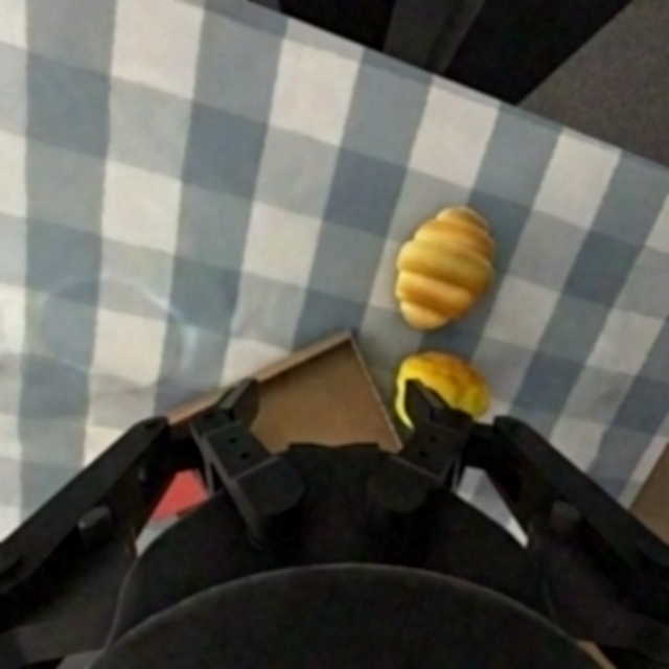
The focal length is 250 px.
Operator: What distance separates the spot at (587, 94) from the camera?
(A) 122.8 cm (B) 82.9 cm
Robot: (B) 82.9 cm
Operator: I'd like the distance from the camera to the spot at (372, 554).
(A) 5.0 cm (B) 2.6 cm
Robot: (A) 5.0 cm
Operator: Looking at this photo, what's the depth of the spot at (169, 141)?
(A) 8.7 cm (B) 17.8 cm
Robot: (B) 17.8 cm
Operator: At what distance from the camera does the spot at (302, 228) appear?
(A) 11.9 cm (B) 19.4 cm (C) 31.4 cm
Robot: (B) 19.4 cm
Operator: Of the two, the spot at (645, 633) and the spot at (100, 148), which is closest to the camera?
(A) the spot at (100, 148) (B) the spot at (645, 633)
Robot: (B) the spot at (645, 633)
